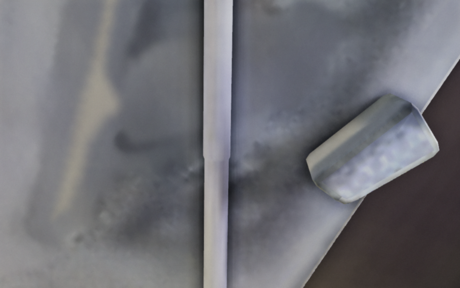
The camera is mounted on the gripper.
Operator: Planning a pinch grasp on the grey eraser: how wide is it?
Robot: 0.023 m
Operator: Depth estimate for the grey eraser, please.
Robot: 0.096 m
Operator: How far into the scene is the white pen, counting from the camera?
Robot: 0.116 m
